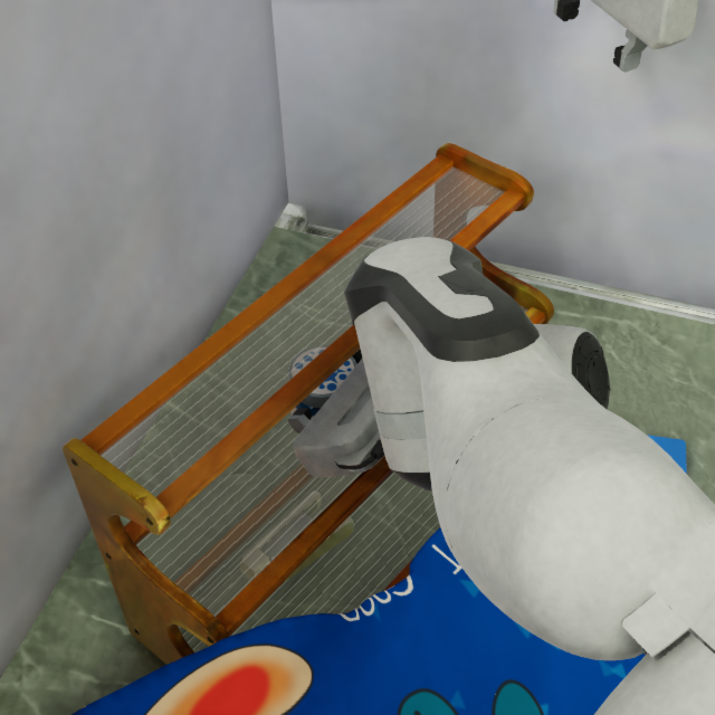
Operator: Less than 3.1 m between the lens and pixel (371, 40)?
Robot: yes
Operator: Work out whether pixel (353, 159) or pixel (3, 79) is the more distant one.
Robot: pixel (353, 159)
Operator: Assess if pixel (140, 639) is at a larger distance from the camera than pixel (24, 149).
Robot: yes
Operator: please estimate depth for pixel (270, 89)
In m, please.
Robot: 1.37
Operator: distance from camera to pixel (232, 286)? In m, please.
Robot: 1.41
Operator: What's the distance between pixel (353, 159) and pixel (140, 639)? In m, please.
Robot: 0.68
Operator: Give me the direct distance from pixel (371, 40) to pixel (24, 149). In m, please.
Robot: 0.54
